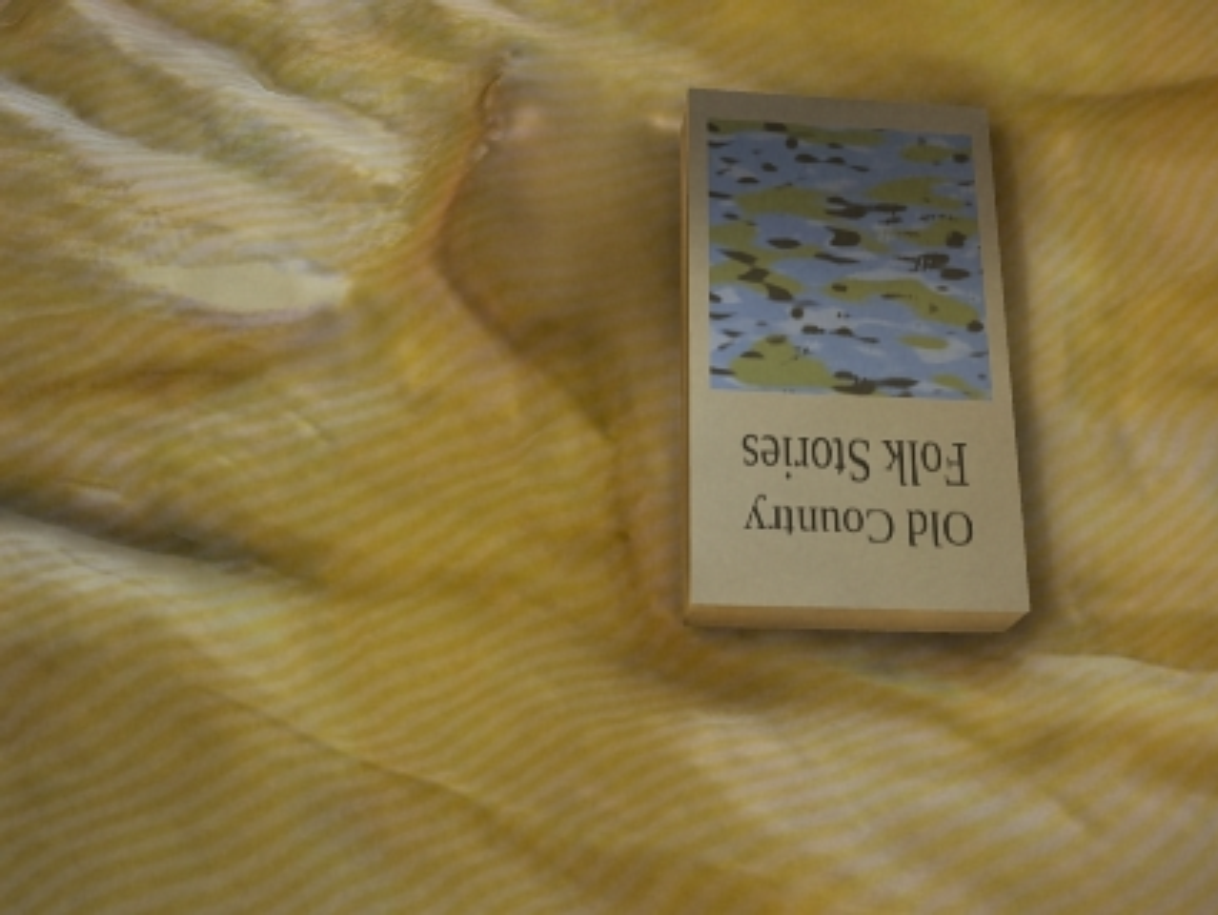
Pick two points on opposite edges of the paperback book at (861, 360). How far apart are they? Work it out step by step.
Physical size ≈ 11.8 cm
Opposite edges: (680, 360), (1008, 360)
Apparent size = 1008 − 680 = 328 px
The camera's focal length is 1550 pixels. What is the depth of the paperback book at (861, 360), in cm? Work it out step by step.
Depth = focal length × physical size ÷ apparent size = 1550 × 11.8 ÷ 328 = 55.8 cm
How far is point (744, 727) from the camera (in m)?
0.507
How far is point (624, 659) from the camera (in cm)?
53.6
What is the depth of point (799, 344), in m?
0.547
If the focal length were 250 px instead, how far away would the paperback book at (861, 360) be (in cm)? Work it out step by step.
Depth = focal length × physical size ÷ apparent size = 250 × 11.8 ÷ 328 = 9.0 cm
